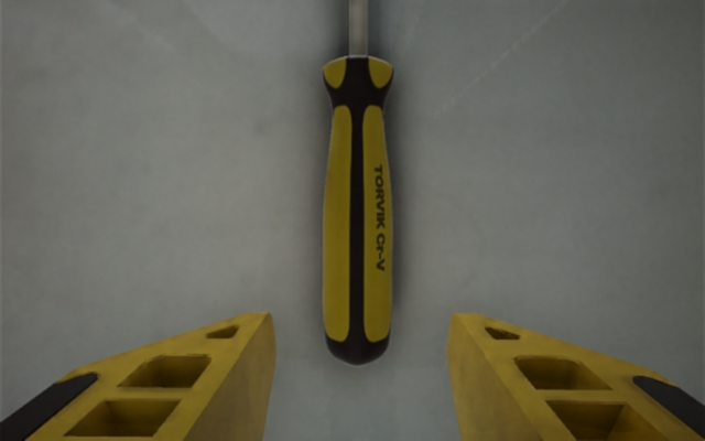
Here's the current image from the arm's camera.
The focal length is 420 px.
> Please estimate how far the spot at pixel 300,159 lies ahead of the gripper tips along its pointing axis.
About 0.06 m.
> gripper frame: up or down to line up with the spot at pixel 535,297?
To aim directly at the spot at pixel 535,297, the end effector must shift, in its own frame, down.
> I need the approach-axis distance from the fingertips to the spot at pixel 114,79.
Around 0.07 m to go.
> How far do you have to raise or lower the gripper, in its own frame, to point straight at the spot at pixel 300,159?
The up/down move of the end effector in its own frame that lines it up with the spot at pixel 300,159 is 0.02 m up.
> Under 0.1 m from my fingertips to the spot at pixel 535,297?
yes
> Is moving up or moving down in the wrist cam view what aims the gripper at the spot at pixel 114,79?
It has to go up to point at the spot at pixel 114,79.
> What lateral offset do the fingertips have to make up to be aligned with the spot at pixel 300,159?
Best guess: 0.02 m left.
